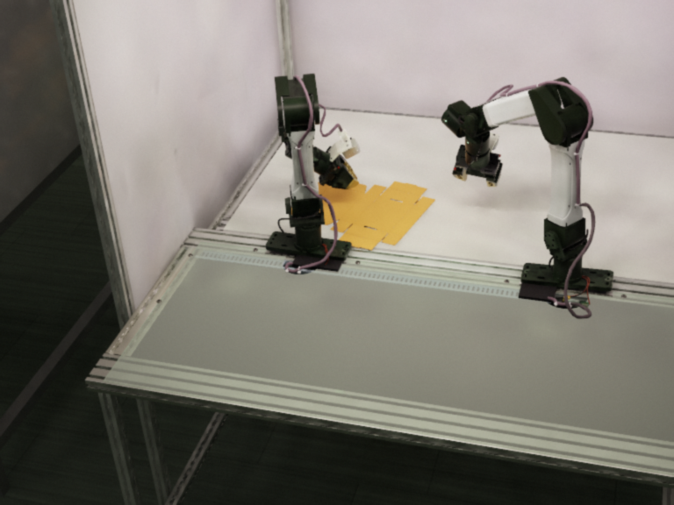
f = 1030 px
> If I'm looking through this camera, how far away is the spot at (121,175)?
220 centimeters
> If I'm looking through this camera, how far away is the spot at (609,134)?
289 centimeters
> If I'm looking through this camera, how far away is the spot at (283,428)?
310 centimeters
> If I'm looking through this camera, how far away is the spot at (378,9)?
294 centimeters
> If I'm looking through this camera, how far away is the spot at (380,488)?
288 centimeters
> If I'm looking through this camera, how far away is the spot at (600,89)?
289 centimeters
